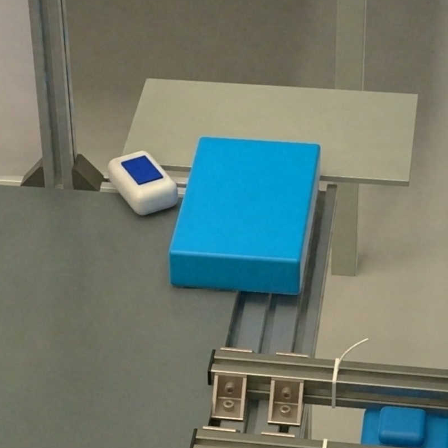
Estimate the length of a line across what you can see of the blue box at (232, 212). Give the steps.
Physical size ≈ 12.7 cm
Edges: (180, 209), (312, 219)
Size in the image = √((312 - 180)² + (219 - 209)²) = 132 px
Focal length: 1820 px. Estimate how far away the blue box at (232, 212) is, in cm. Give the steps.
Depth = focal length × physical size / size in the image = 1820 × 12.7 / 132 = 175.1 cm
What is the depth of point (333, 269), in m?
2.93
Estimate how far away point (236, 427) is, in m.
1.58
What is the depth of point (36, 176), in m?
1.86
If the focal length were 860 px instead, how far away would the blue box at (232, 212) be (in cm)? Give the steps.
Depth = focal length × physical size / size in the image = 860 × 12.7 / 132 = 82.7 cm
